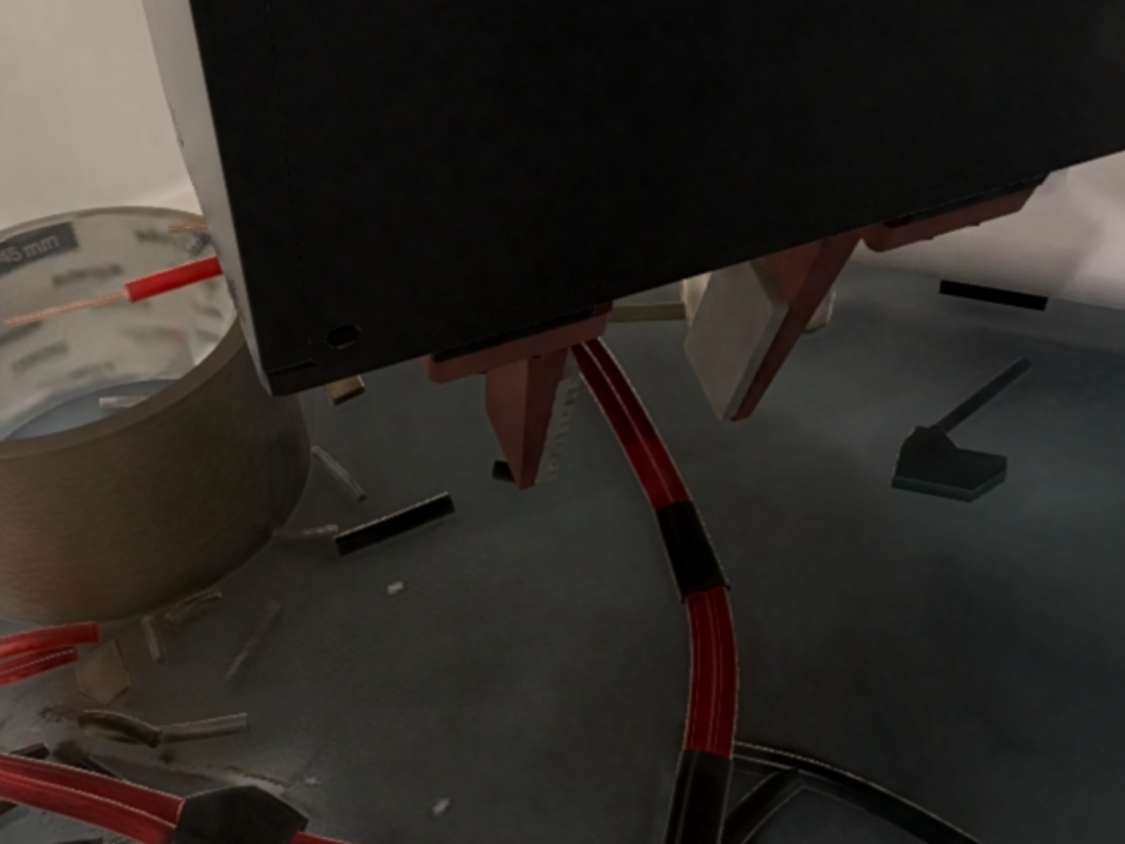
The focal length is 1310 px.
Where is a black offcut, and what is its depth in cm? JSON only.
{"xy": [441, 510], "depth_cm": 27.2}
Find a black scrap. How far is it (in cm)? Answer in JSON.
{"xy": [968, 472], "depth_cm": 26.4}
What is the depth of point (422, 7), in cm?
10.9
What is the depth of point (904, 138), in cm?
15.7
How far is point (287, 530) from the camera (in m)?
0.274
